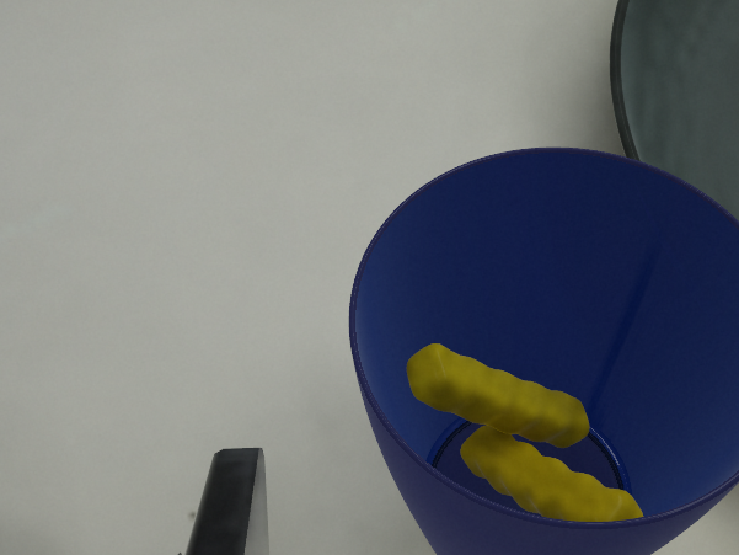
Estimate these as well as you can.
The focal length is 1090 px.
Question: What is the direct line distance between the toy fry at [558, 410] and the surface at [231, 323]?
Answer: About 9.0 centimetres

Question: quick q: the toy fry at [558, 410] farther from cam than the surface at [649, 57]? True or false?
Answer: False

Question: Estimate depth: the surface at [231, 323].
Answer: About 28.4 centimetres

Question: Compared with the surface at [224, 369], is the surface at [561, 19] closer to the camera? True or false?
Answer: False

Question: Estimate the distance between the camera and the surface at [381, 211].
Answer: About 30.4 centimetres

